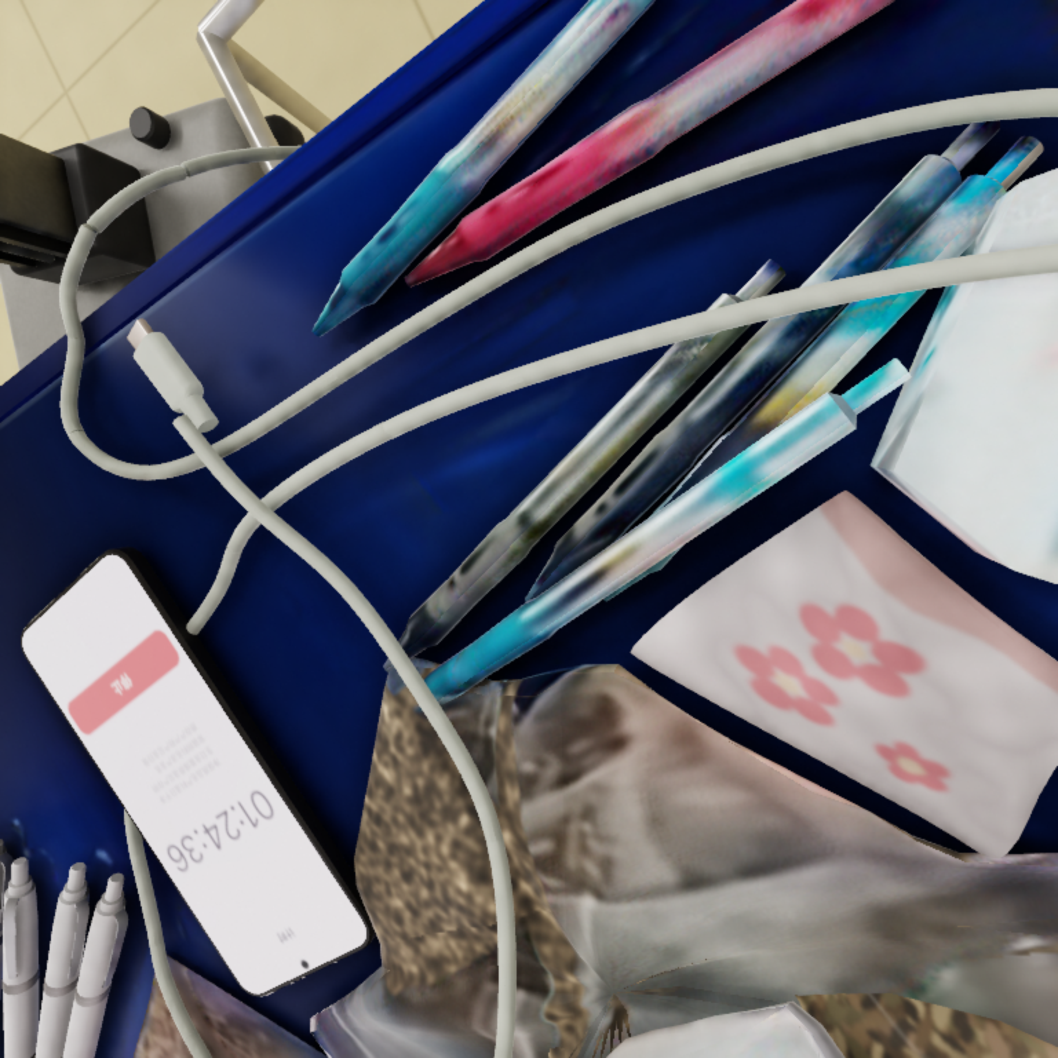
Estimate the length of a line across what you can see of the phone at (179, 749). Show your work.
Physical span ≈ 15.8 cm
Edge pixels: (71, 582), (322, 968)
Apparent span = sqrt((322 - 71)^2 + (968 - 582)^2) = 460 px
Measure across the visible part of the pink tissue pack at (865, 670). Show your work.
Physical span ≈ 5.1 cm
Edge pixels: (816, 758), (928, 560)
Apparent span = sqrt((928 - 816)^2 + (758 - 560)^2) = 227 px
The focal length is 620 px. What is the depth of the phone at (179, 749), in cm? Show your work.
Depth = focal length * physical span / apparent span = 620 * 15.8 / 460 = 21.3 cm
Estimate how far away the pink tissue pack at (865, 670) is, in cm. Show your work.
Depth = focal length * physical span / apparent span = 620 * 5.1 / 227 = 13.9 cm
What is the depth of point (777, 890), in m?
0.146
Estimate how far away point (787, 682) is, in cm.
14.2
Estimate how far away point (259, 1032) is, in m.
0.230
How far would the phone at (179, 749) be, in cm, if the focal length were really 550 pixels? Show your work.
Depth = focal length * physical span / apparent span = 550 * 15.8 / 460 = 18.9 cm
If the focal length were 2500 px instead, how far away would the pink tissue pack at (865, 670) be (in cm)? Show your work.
Depth = focal length * physical span / apparent span = 2500 * 5.1 / 227 = 56.2 cm
